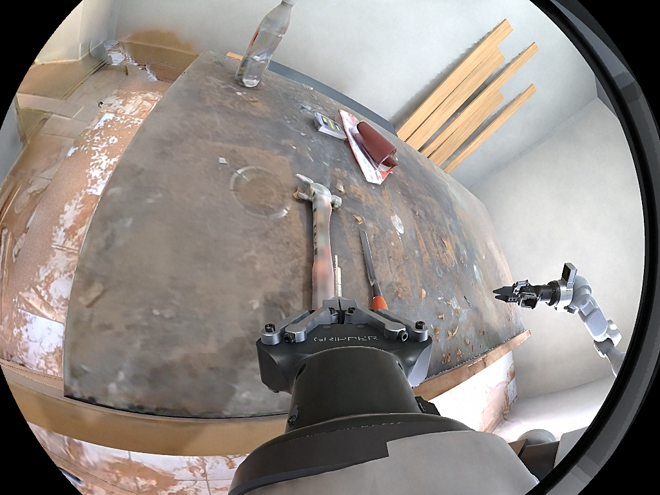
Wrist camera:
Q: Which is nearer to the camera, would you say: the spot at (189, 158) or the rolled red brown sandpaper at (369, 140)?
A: It looks like the spot at (189, 158) is nearer.
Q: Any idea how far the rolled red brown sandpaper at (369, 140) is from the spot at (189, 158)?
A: Around 15.5in.
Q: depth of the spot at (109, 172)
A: Maybe 31.6in.
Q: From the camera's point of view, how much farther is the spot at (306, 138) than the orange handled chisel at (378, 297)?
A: Roughly 4.0in farther from the camera.
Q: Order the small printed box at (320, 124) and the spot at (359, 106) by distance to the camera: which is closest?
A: The small printed box at (320, 124) is in front.
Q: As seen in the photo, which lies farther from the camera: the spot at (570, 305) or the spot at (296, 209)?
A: Looks like the spot at (570, 305).
